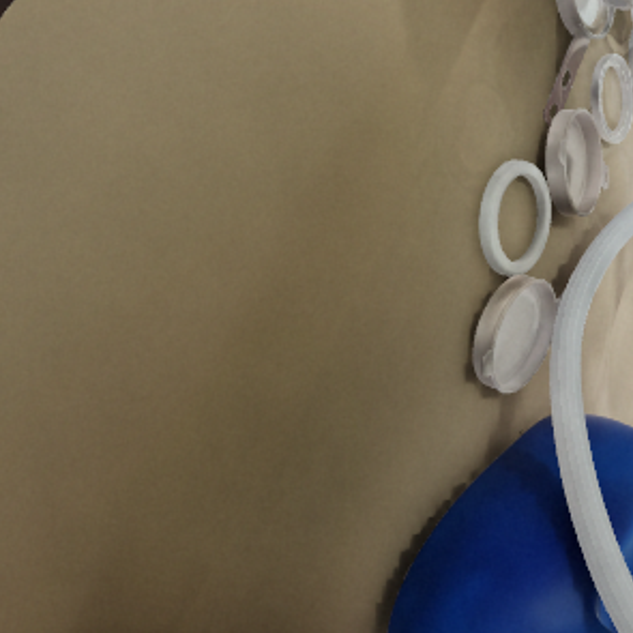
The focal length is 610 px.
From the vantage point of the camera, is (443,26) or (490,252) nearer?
(443,26)

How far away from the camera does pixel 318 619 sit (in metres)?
0.253

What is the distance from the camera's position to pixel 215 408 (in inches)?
7.97

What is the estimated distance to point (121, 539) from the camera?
0.609ft

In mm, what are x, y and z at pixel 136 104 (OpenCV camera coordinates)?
(-54, -59, 164)

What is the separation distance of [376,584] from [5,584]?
0.176 meters

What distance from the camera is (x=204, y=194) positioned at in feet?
0.607

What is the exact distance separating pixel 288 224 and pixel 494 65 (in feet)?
0.450

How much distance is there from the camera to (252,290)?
204 millimetres

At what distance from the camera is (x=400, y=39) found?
0.728 ft

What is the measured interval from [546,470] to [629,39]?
0.971 ft

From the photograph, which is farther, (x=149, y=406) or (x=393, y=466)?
(x=393, y=466)

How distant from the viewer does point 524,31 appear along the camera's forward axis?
27.2cm

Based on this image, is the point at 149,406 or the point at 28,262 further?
the point at 149,406

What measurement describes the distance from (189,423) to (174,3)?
0.427ft

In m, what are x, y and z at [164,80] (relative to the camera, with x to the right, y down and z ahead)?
(-0.047, -0.068, 0.168)

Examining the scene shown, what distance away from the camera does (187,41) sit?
0.169 meters
